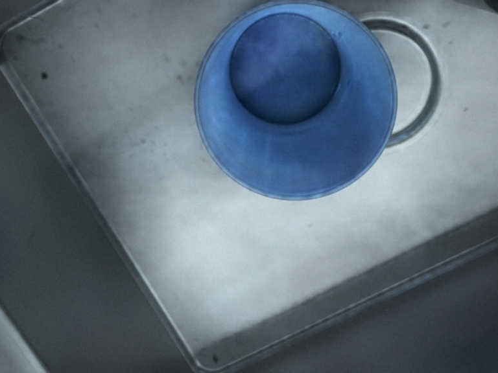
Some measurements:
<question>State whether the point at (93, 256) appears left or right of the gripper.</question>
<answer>left</answer>
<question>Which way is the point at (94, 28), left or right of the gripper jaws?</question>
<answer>left</answer>
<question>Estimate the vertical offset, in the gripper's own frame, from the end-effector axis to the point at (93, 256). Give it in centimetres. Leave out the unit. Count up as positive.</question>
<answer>-4.0</answer>
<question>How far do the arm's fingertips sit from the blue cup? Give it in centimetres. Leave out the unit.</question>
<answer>13.4</answer>
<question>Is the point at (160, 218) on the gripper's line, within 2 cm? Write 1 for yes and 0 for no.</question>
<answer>0</answer>
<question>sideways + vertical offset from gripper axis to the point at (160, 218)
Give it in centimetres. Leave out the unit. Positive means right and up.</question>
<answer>-4.1, -3.2</answer>
